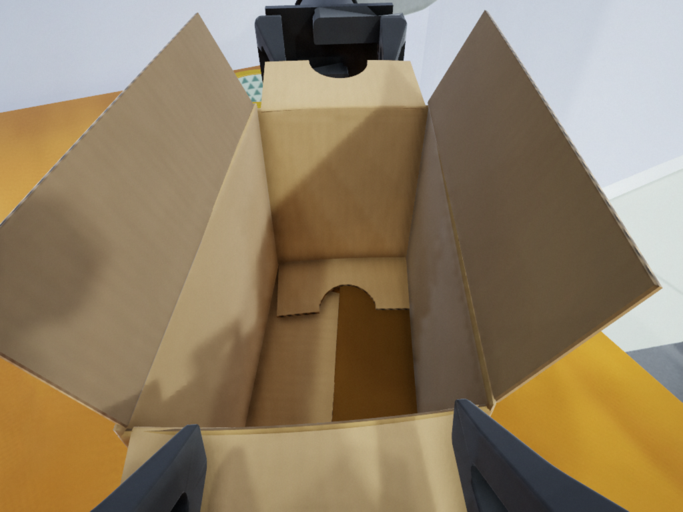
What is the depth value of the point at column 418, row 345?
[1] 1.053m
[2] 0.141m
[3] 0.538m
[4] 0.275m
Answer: [4] 0.275m
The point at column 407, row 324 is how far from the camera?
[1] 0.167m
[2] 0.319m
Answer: [2] 0.319m
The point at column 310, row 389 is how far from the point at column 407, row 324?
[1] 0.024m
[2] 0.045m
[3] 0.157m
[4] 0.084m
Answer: [4] 0.084m
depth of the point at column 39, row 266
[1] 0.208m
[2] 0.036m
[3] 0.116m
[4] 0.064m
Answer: [3] 0.116m
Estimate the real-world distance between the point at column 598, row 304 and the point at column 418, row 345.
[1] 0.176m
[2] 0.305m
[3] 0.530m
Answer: [1] 0.176m
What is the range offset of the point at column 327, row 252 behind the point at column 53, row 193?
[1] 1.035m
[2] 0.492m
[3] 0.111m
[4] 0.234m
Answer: [4] 0.234m
